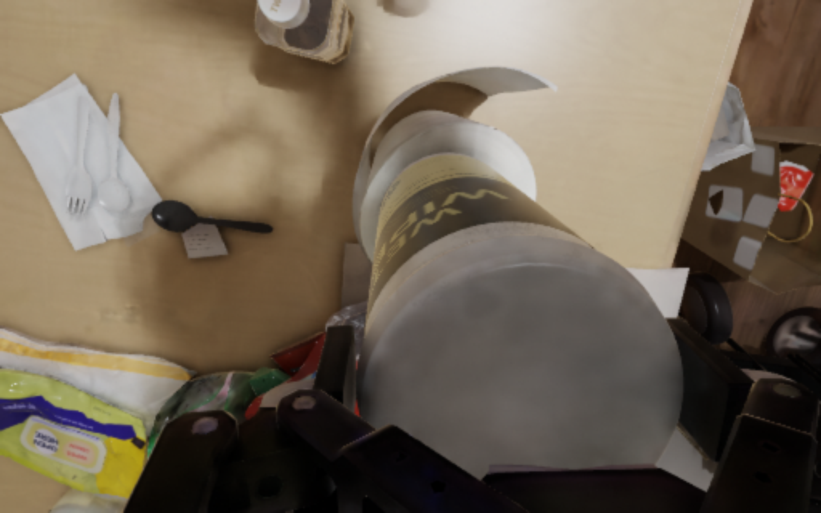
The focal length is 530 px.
Horizontal alignment with the white paper towel roll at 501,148 requires moving which way, left or right? Answer: right
5 in forward along the gripper axis — would that still leave it short of the white paper towel roll? Answer: Yes
Quick sanity check: is the clear bottle at 324,23 closer than 20 in to the end effector tips? Answer: Yes
Check whether point 520,172 sits less than 5 in away from the jaw tips. Answer: No
Is the gripper's aim off point 390,161 by no more than 0.8 in? Answer: No
to reach point 414,230 the gripper should move how much each direction in its frame
Use inches. Use signs: + is right and up and forward. Answer: (-1.0, 1.1, 0.6)
